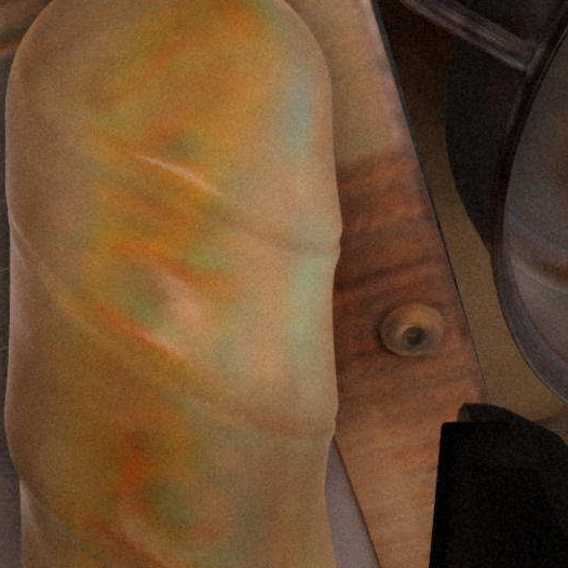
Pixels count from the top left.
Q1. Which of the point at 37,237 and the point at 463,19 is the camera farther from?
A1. The point at 463,19.

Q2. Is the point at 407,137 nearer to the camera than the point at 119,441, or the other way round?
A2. The point at 119,441.

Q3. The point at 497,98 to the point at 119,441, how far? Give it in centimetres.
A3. 6.7 centimetres.

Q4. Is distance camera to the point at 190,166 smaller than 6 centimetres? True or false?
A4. False.

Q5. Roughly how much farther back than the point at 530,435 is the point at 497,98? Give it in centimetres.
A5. 3.5 centimetres.

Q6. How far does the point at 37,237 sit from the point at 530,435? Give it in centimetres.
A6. 4.9 centimetres.

